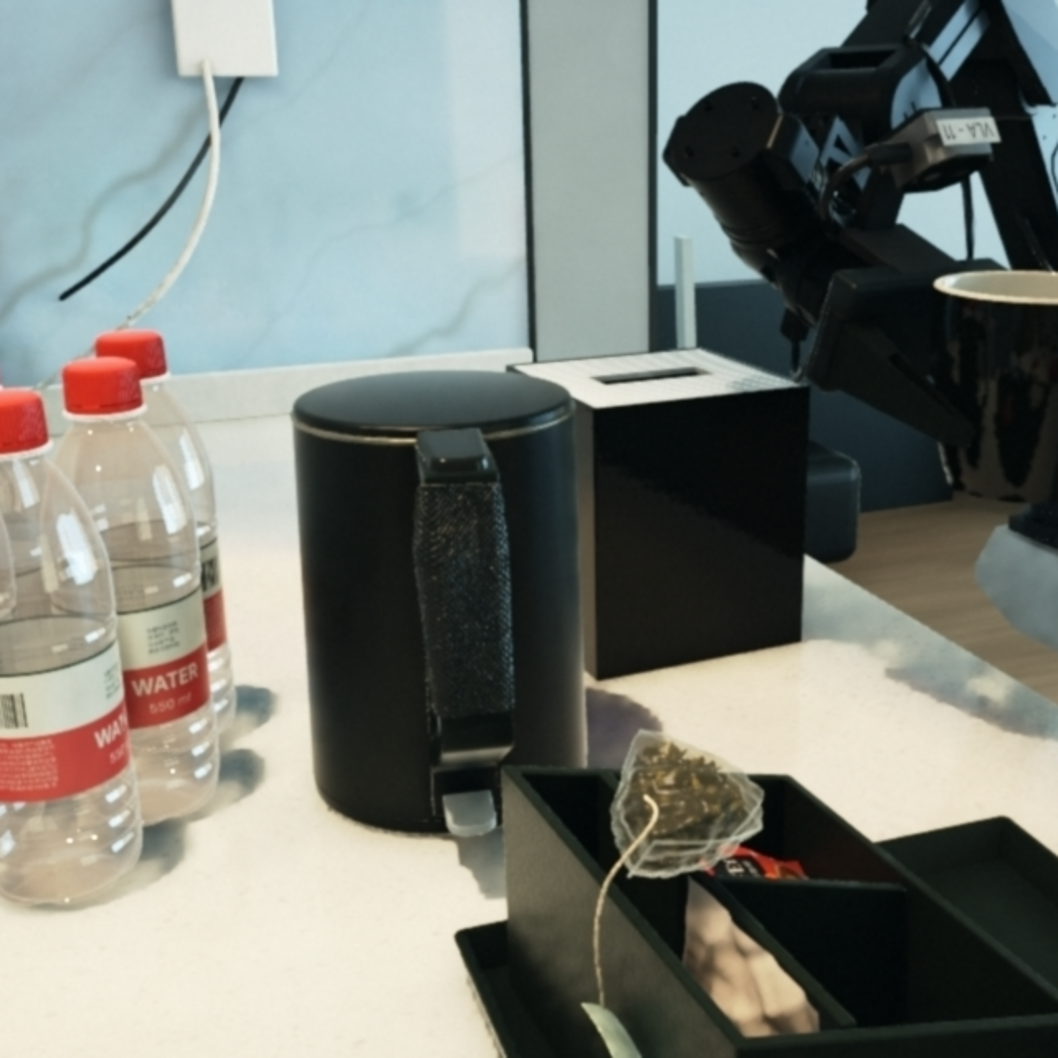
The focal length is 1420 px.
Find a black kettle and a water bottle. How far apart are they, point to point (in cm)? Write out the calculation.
Black kettle: at (490, 483), depth ≈ 52.6 cm
Water bottle: at (25, 521), depth ≈ 51.6 cm
Gap across the image ≈ 16.9 cm
Depth gap = 52.6 − 51.6 = 1.0 cm
Total distance = √(gap across the image² + depth gap²) = √(16.9² + 1.0²) = 16.9 cm
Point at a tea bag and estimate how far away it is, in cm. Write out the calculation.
Pixel: (703, 815)
Edge pixels: (614, 795), (749, 836)
Size in pixels = √((749 − 614)² + (836 − 795)²) = 141 px
Actual size ≈ 4.1 cm
Distance from the camera = focal length × actual size / size in pixels = 1420 × 4.1 / 141 = 41.3 cm
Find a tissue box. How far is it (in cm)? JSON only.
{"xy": [726, 381], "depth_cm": 78.8}
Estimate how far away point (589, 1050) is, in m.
0.435
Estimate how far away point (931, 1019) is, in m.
0.460
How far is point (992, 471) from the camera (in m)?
0.629
